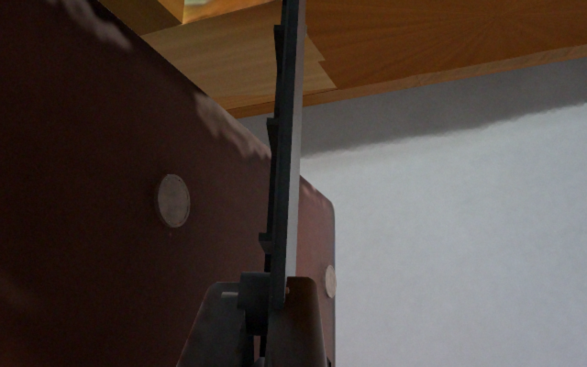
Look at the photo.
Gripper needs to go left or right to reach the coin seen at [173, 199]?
left

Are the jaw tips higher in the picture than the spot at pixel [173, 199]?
no

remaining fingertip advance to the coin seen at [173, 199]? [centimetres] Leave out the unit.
11.6

